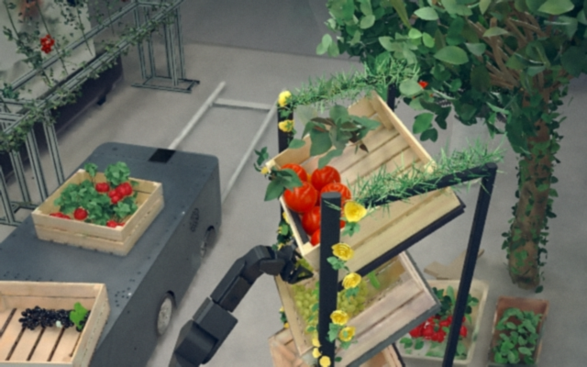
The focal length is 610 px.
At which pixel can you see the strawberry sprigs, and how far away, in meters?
(104,215), 2.655 meters

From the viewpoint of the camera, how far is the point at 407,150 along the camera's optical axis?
1695 mm

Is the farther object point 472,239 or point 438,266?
point 438,266

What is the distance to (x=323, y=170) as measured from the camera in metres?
1.72

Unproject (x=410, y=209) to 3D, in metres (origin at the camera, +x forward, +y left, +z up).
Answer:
(1.442, -0.277, -0.062)

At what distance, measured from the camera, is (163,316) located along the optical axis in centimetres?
277.5

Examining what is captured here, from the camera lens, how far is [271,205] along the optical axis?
3746mm

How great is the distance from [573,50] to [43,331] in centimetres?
209.5

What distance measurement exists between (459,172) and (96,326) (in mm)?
1469

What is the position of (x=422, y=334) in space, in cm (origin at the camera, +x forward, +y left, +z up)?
(275.8, -58.4, -68.4)

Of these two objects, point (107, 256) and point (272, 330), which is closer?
point (107, 256)

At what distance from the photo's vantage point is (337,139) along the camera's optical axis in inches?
60.82

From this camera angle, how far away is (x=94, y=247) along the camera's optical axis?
262.4cm

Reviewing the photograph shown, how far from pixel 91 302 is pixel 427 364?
4.684 feet

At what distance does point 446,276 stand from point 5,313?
2.08 m

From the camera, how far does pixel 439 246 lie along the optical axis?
343.6 centimetres

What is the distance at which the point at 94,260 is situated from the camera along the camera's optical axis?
8.467ft

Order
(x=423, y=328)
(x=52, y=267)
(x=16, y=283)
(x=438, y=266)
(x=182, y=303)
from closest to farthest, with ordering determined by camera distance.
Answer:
(x=16, y=283) → (x=52, y=267) → (x=423, y=328) → (x=182, y=303) → (x=438, y=266)
